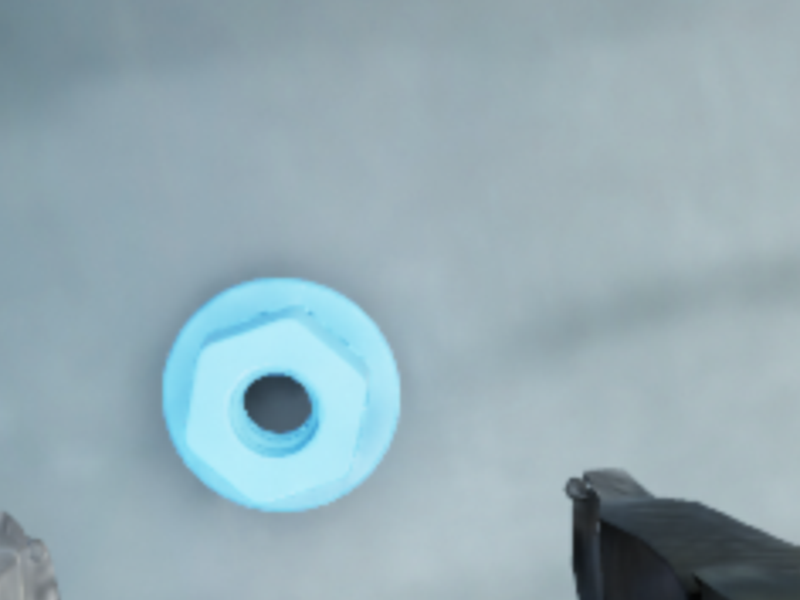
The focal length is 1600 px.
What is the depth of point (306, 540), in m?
0.241
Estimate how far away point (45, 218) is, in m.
0.232
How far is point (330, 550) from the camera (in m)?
0.241
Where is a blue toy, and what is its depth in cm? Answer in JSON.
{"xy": [218, 350], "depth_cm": 22.0}
